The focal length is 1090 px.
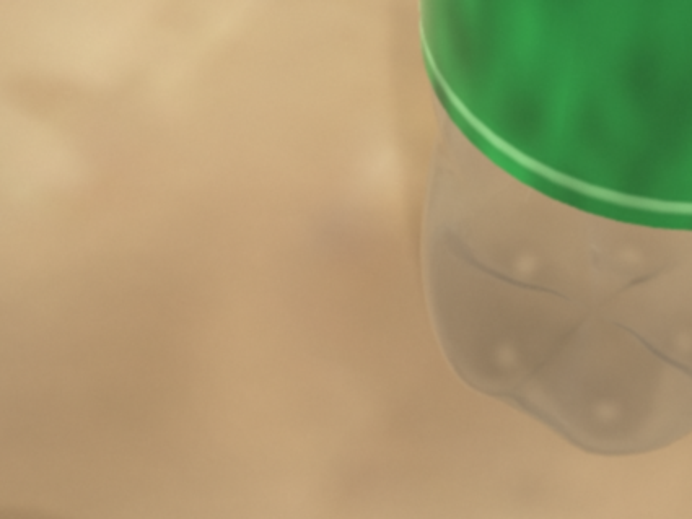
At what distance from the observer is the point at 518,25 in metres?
0.15

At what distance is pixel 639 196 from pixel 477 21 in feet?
0.12

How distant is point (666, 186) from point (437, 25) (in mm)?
46

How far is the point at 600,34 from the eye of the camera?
14.6 centimetres

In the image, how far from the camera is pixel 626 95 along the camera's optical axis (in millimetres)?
153

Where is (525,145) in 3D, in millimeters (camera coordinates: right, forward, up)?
(29, 174, 18)

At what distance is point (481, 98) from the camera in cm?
17.6

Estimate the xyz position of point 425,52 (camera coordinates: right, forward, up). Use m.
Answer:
(0.014, 0.194, 0.037)

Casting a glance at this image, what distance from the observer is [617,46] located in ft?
0.48

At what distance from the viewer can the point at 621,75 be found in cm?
15.0

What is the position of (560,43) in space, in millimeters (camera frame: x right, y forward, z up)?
(30, 151, 31)

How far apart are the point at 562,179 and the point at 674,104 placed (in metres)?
0.03

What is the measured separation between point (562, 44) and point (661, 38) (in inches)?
0.59

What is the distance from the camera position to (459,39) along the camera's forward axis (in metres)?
0.17

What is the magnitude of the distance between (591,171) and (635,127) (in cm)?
1.4

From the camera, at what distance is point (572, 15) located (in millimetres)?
146

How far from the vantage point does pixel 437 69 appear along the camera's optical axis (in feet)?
0.62
